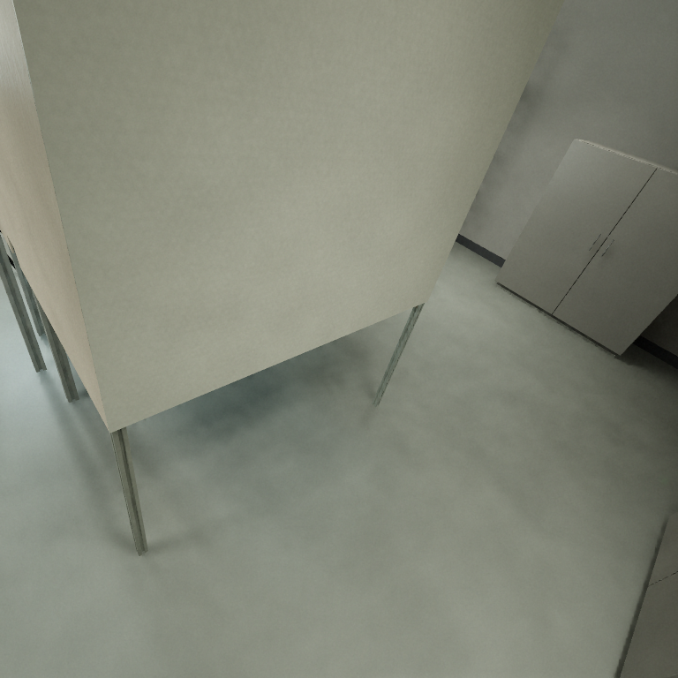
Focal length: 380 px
(1) How much is the distance from the spot at (x=16, y=497) to the spot at (x=214, y=59)? I need it in m. Leave out the unit.
Solution: 1.54
(2) For the spot at (x=103, y=436) and the spot at (x=214, y=59), how much farther from the camera is the first? I need it in m. Leave out the unit.
Solution: 1.01
(3) Let me check the distance from the spot at (x=556, y=580) to the spot at (x=472, y=385). I need it in m. Leave out the unit.
Solution: 1.09
(4) How far is the spot at (x=150, y=618) to the spot at (x=103, y=436)? I need it in m. Leave out the unit.
Solution: 0.72
